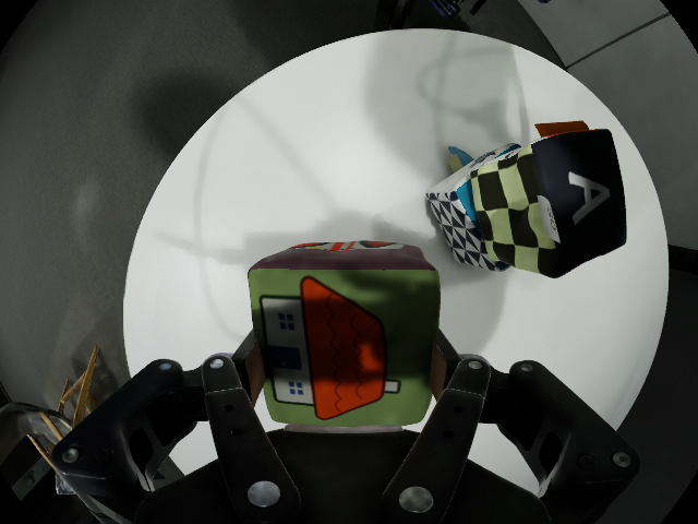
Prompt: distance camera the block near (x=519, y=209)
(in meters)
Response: About 0.137 m.

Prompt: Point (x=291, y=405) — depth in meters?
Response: About 0.113 m.

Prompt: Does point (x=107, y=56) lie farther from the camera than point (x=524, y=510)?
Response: Yep.

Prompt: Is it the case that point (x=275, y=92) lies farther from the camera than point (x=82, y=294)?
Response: Nope.

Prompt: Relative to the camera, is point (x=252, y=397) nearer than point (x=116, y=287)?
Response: Yep.

